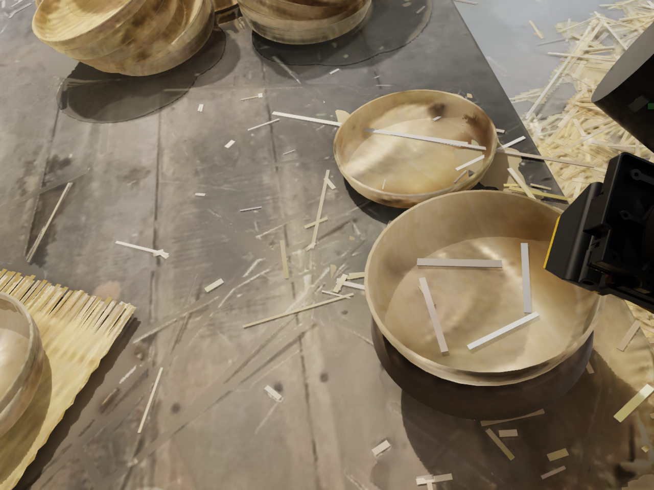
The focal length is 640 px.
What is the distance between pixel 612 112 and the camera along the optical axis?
247mm

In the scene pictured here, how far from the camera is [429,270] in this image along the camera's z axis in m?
0.47

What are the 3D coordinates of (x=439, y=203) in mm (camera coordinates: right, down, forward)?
(84, -31, 482)

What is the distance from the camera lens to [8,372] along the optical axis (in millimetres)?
540

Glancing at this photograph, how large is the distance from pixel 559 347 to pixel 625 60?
0.21 meters

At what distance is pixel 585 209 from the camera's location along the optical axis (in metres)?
0.36

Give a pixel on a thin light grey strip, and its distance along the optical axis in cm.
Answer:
(528, 287), 44.7 cm

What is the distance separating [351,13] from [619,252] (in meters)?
0.59

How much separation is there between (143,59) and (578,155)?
0.54 metres

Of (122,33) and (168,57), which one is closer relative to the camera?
(122,33)

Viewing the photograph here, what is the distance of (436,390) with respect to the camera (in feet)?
1.37

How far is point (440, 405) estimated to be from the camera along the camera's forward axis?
42.3 centimetres

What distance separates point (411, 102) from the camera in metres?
0.71

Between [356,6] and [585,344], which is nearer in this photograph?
[585,344]

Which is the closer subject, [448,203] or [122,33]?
[448,203]

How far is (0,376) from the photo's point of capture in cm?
53.9

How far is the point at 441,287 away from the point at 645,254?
6.41 inches

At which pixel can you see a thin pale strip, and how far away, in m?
[423, 287], 0.460 m

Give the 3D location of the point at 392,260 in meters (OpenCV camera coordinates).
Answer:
(0.049, 0.011, 0.479)

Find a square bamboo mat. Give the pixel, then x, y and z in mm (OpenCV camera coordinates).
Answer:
(28,448), at (-233, 159, 502)
